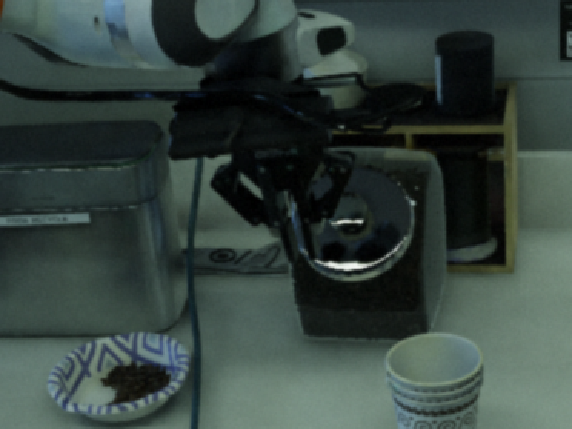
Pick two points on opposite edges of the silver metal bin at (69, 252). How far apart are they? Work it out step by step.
Real size ~ 24.7 cm
Edges: (56, 123), (71, 336)
Size in pixels = sqrt((71 - 56)**2 + (336 - 123)**2) = 214 px
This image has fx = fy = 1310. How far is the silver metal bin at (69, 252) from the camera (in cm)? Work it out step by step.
Depth = focal length * real size / size in pixels = 1310 * 24.7 / 214 = 151.2 cm
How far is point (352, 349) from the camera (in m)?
1.463
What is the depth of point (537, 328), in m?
1.477
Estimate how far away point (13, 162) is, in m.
1.427
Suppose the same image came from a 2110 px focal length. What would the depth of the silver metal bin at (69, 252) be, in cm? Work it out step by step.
Depth = focal length * real size / size in pixels = 2110 * 24.7 / 214 = 243.5 cm
